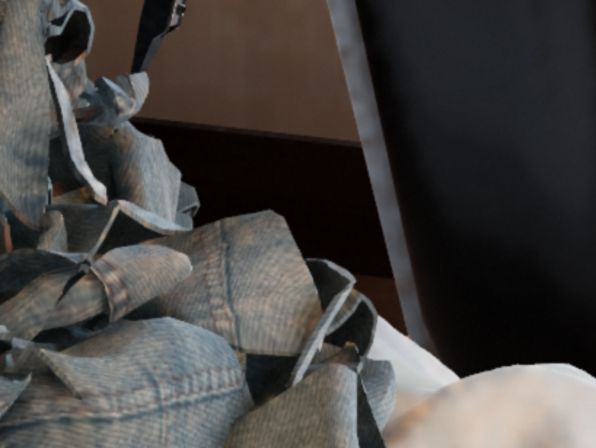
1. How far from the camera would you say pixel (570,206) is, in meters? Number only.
2.77
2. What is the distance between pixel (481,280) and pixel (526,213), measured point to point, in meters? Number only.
0.06
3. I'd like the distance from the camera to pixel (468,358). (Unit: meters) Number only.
2.86
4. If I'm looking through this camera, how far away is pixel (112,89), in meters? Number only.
2.37
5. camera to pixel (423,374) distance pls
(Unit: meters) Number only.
2.59
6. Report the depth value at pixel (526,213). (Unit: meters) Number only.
2.78
